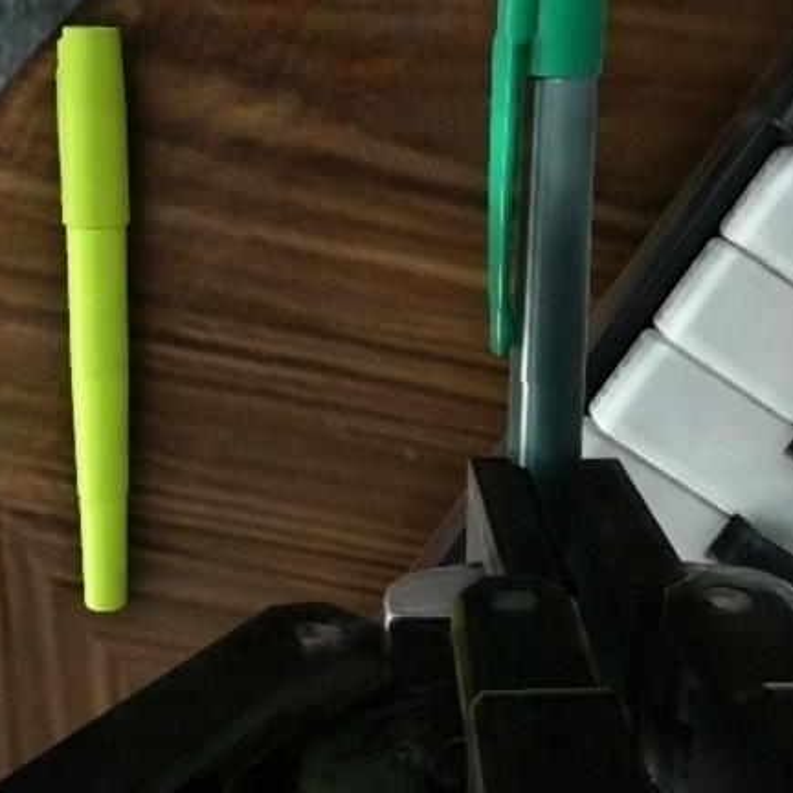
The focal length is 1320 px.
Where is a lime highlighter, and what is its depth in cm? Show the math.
Position in the image: (87, 265)
Edge pixels: (96, 228), (108, 611)
Span in pixels = sqrt((108 - 96)^2 + (611 - 228)^2) = 383 px
True span ≈ 7.7 cm
Distance from the camera = focal length * true span / span in pixels = 1320 * 7.7 / 383 = 26.5 cm
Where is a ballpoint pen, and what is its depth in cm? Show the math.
Position in the image: (549, 312)
Edge pixels: (490, 272), (589, 278)
Span in pixels = sqrt((589 - 490)^2 + (278 - 272)^2) = 99 px
True span ≈ 1.2 cm
Distance from the camera = focal length * true span / span in pixels = 1320 * 1.2 / 99 = 16.0 cm
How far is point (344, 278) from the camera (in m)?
0.258
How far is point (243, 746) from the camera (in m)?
0.105
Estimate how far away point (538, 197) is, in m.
0.153
